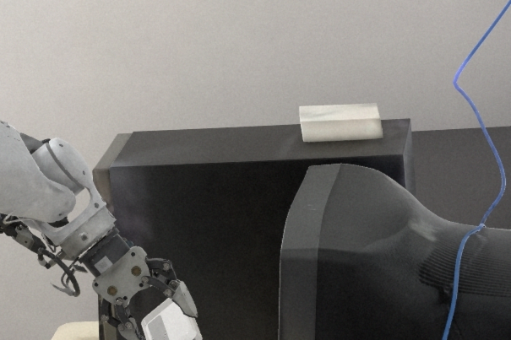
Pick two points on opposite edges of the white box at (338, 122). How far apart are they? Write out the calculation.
Actual span ≈ 11.9 cm
Edge pixels: (300, 124), (380, 120)
Apparent span = √((380 − 300)² + (124 − 120)²) = 80 px
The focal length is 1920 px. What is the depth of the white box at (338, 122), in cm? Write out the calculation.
Depth = focal length × actual span ÷ apparent span = 1920 × 11.9 ÷ 80 = 285.6 cm
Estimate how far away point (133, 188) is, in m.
2.843
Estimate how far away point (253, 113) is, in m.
4.300
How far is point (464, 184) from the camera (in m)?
3.812
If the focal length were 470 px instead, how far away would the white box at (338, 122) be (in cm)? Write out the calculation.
Depth = focal length × actual span ÷ apparent span = 470 × 11.9 ÷ 80 = 69.9 cm
